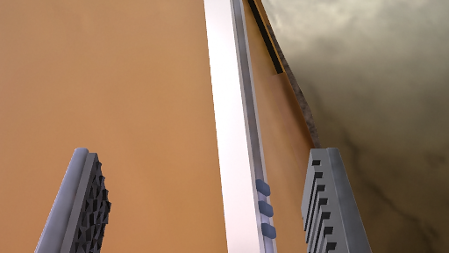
what's the side-to-side gap from the fingers to the utility knife @ <251, 186>
(in millimeters) Use signs: + is right.
13

How far away from the fingertips is point <208, 29>, in millimeters?
68

Right or left: which way to slide the gripper toward point <153, 36>?
left

